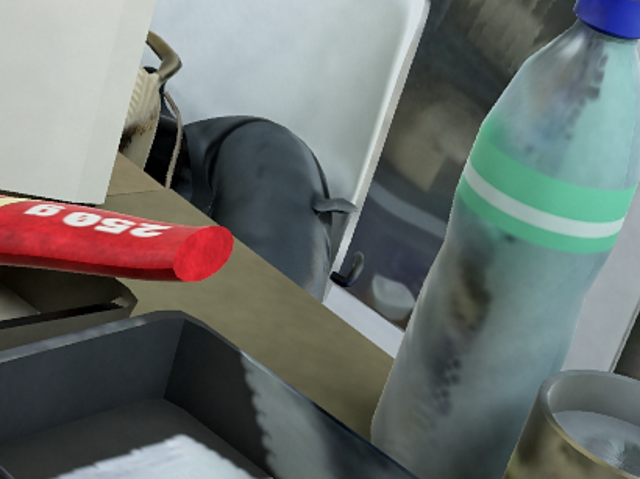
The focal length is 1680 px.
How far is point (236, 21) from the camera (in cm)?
157.6
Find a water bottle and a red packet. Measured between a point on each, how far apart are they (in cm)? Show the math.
Water bottle: at (453, 379), depth ~ 69.4 cm
Red packet: at (46, 244), depth ~ 70.5 cm
Difference in the image plane ~ 17.8 cm
Depth difference = 70.5 - 69.4 = 1.1 cm
Total distance = sqrt(difference in the image plane**2 + depth difference**2) = sqrt(17.8**2 + 1.1**2) = 17.8 cm
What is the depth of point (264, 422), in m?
0.679
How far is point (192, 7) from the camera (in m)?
1.588
